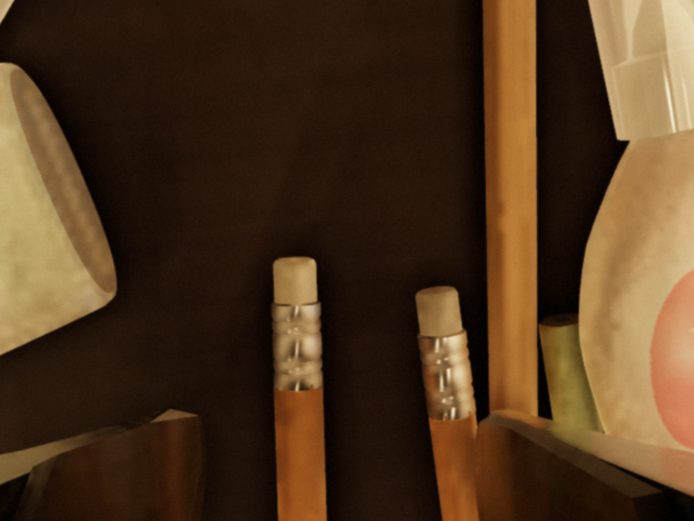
the surface at x=615, y=423 range from camera (cm):
10.8
the orange-brown pencil at x=521, y=351 distance from lens (cm):
11.4
viewer distance to the surface at x=192, y=159 (cm):
11.5
closer one (the surface at x=116, y=229, the surface at x=544, y=503):
surface at x=544, y=503
depth of the surface at x=328, y=459 (cm):
12.4
